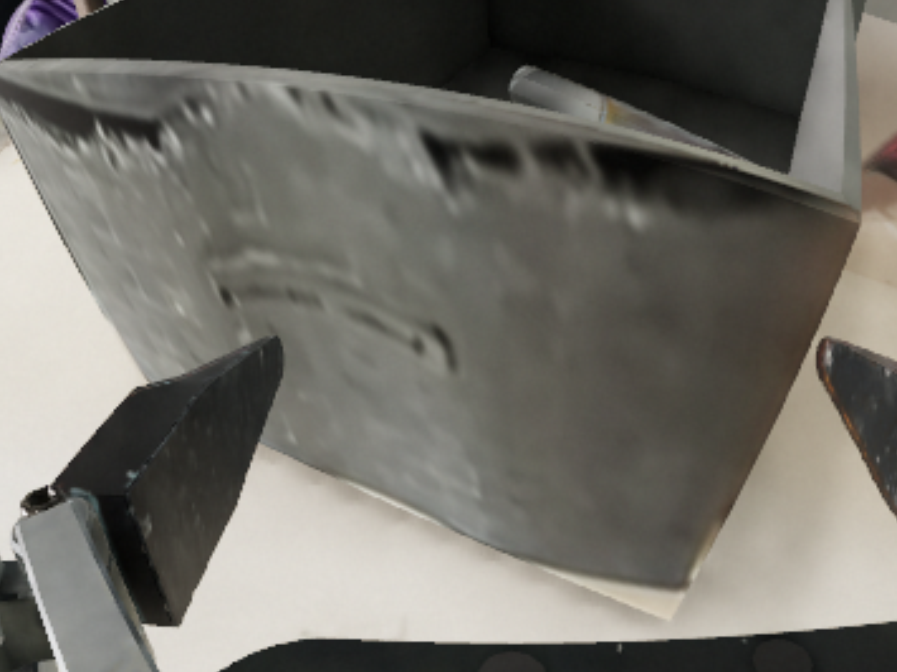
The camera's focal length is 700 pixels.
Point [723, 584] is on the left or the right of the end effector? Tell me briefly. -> The answer is right.
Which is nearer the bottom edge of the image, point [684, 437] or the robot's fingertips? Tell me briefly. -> Point [684, 437] is nearer the bottom of the image than the robot's fingertips.
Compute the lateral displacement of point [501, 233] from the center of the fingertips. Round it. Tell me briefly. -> Approximately 1 cm to the left.
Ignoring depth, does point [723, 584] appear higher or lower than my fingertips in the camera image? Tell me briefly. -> In the camera image, point [723, 584] appears lower than the fingertips.
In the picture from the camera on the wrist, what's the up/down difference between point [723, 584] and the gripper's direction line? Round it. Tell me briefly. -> Move 15 cm down.
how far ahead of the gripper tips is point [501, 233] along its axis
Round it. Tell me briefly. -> It's 2 cm.
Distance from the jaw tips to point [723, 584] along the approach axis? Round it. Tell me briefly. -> About 8 cm, forward only.
